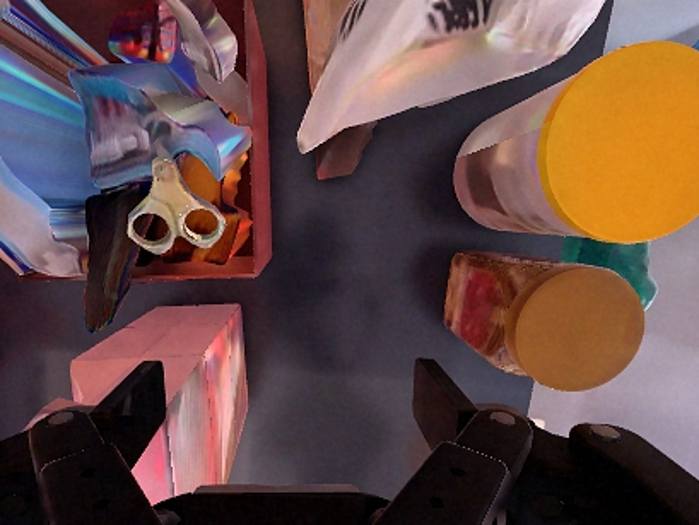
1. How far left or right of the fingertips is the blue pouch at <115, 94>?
0.095 meters to the left.
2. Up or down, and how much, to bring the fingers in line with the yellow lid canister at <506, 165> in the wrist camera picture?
0.088 meters up.
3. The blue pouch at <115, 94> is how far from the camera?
Approximately 0.203 meters.
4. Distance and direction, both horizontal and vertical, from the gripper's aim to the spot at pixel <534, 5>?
0.139 meters to the right, 0.177 meters up.
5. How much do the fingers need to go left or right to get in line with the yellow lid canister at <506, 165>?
0.134 meters to the right.
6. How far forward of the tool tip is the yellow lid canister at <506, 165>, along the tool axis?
Approximately 0.115 meters.
